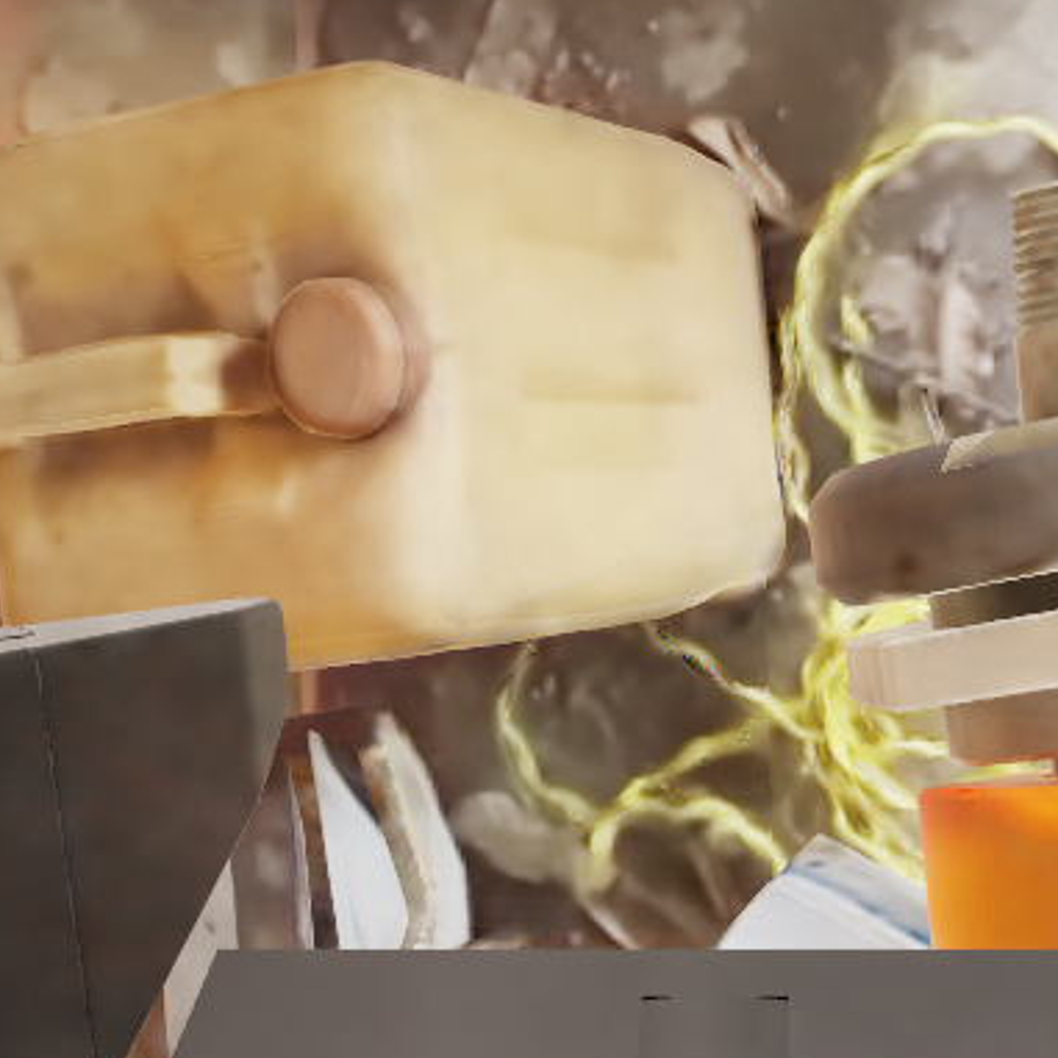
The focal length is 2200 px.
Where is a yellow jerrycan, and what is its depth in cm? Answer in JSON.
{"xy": [131, 317], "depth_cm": 90.2}
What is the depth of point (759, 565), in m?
1.109
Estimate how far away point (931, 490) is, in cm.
22.9
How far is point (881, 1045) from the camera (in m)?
0.098
